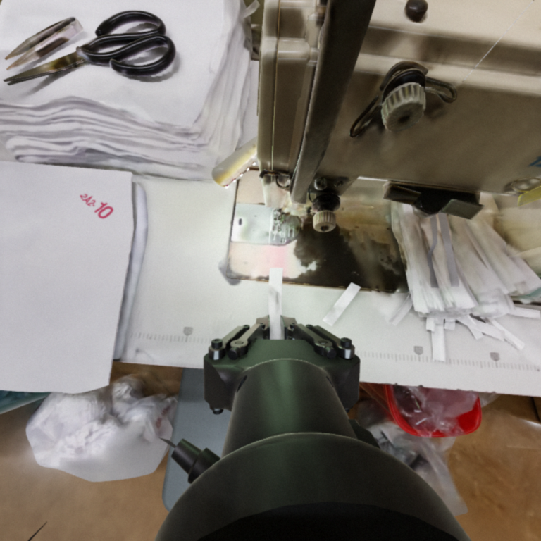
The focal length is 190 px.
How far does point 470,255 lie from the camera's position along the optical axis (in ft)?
0.765

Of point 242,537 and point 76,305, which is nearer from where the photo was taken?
point 242,537

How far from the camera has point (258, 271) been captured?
271mm

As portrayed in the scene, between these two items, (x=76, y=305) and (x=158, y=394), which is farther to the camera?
(x=158, y=394)

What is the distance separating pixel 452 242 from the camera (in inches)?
9.67

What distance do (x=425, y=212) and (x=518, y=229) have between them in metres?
0.185

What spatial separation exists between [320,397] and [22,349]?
0.344 m

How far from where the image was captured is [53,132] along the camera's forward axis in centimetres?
27.0

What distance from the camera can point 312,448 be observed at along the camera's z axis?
37 mm

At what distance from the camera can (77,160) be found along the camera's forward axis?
0.286 metres

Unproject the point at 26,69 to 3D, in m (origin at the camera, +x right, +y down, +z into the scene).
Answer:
(-0.343, -0.282, 0.271)

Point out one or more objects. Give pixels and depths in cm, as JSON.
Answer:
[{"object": "metal thread snips", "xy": [39, 49], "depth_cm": 26.5}, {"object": "black scissors", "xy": [103, 33], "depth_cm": 26.5}, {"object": "rounded elongated bar", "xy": [222, 178], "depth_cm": 18.1}]

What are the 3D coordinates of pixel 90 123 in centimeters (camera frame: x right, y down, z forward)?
(-24.2, -19.7, 25.9)

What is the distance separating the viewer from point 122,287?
0.796ft

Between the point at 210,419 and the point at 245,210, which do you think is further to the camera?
the point at 210,419

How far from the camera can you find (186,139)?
0.265 m

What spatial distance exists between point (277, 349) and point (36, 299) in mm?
312

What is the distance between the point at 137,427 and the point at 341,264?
3.074 ft
